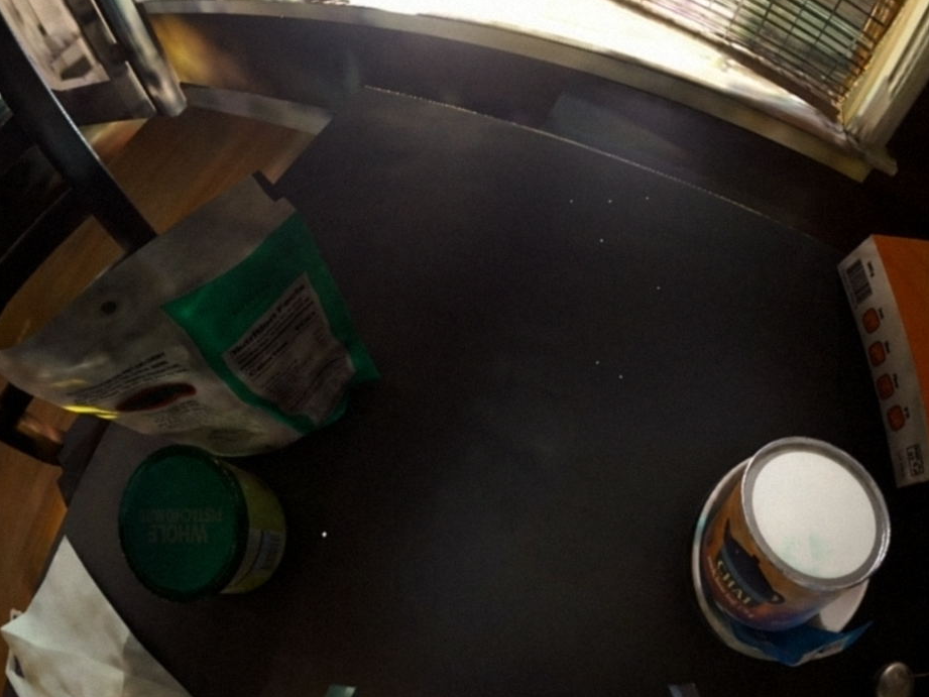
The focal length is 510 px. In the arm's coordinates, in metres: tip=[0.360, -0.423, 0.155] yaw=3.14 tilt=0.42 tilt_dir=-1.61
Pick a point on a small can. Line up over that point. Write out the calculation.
Small can: pixel (752, 601)
Spot straight below the gripper: (508, 631)
Gap right in the image ≈ 0.117 m
Gap up in the image ≈ 0.014 m
Image right, in the arm's axes = (cos(yaw), sin(yaw)) = (cos(3.14), sin(3.14)) = (-1.000, 0.002)
Image up, in the arm's axes = (-sin(yaw), cos(yaw)) = (-0.002, -1.000)
Move = gap right × image right + gap up × image up = 0.117 × (-1.000, 0.002) + 0.014 × (-0.002, -1.000) = (-0.117, -0.014) m
Goal = tip + move = (0.360, -0.423) + (-0.117, -0.014) = (0.243, -0.437) m
Length of the move = √((-0.117)² + (-0.014)²) = 0.118 m
Lined up already (within 0.02 m)? 0.118 ≥ 0.02, so no
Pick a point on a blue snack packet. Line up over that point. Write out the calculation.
Blue snack packet: pixel (812, 642)
Spot straight below the gripper: (508, 631)
Gap right in the image ≈ 0.155 m
Gap up in the image ≈ -0.016 m
Image right, in the arm's axes = (cos(yaw), sin(yaw)) = (cos(3.14), sin(3.14)) = (-1.000, 0.002)
Image up, in the arm's axes = (-sin(yaw), cos(yaw)) = (-0.002, -1.000)
Move = gap right × image right + gap up × image up = 0.155 × (-1.000, 0.002) + (-0.016) × (-0.002, -1.000) = (-0.155, 0.016) m
Goal = tip + move = (0.360, -0.423) + (-0.155, 0.016) = (0.205, -0.407) m
Length of the move = √((-0.155)² + 0.016²) = 0.156 m
Lined up already (within 0.02 m)? 0.156 ≥ 0.02, so no
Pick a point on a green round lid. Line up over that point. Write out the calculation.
Green round lid: pixel (180, 515)
Spot straight below the gripper: (508, 631)
Gap right in the image ≈ -0.178 m
Gap up in the image ≈ 0.052 m
Image right, in the arm's axes = (cos(yaw), sin(yaw)) = (cos(3.14), sin(3.14)) = (-1.000, 0.002)
Image up, in the arm's axes = (-sin(yaw), cos(yaw)) = (-0.002, -1.000)
Move = gap right × image right + gap up × image up = -0.178 × (-1.000, 0.002) + 0.052 × (-0.002, -1.000) = (0.178, -0.052) m
Goal = tip + move = (0.360, -0.423) + (0.178, -0.052) = (0.538, -0.475) m
Length of the move = √(0.178² + (-0.052)²) = 0.185 m
Lined up already (within 0.02 m)? 0.185 ≥ 0.02, so no
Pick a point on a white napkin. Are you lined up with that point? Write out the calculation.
White napkin: pixel (92, 695)
Spot straight below the gripper: (508, 631)
Gap right in the image ≈ -0.297 m
Gap up in the image ≈ -0.097 m
Image right, in the arm's axes = (cos(yaw), sin(yaw)) = (cos(3.14), sin(3.14)) = (-1.000, 0.002)
Image up, in the arm's axes = (-sin(yaw), cos(yaw)) = (-0.002, -1.000)
Move = gap right × image right + gap up × image up = -0.297 × (-1.000, 0.002) + (-0.097) × (-0.002, -1.000) = (0.297, 0.096) m
Goal = tip + move = (0.360, -0.423) + (0.297, 0.096) = (0.657, -0.327) m
Length of the move = √(0.297² + 0.096²) = 0.312 m
Lined up (within 0.02 m)? 0.312 ≥ 0.02, so no
